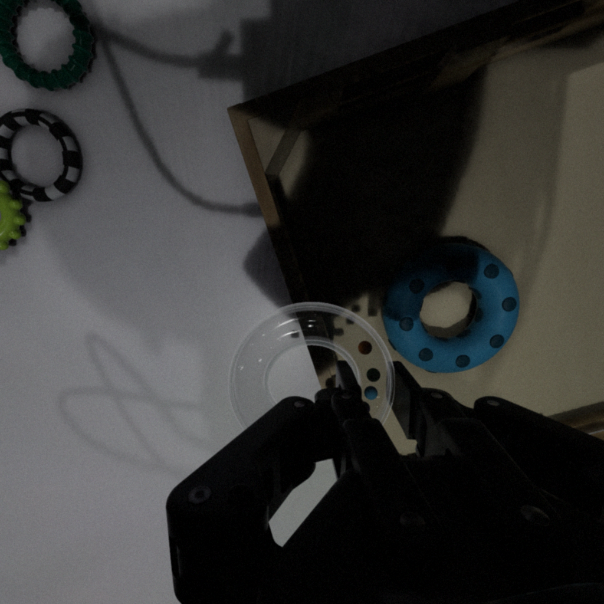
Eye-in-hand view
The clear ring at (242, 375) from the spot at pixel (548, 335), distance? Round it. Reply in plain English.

The distance is about 25 centimetres.

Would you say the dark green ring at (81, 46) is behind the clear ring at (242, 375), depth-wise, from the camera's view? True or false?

True

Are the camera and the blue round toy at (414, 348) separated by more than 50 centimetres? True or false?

False

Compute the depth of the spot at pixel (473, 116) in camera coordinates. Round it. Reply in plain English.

Roughly 21 centimetres.

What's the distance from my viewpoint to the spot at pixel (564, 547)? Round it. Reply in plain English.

It's 6 centimetres away.

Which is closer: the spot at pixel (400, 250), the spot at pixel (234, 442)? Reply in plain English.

The nearer one is the spot at pixel (234, 442).

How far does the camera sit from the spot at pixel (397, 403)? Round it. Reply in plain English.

Around 15 centimetres.

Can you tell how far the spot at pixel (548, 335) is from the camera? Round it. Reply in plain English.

It's 25 centimetres away.

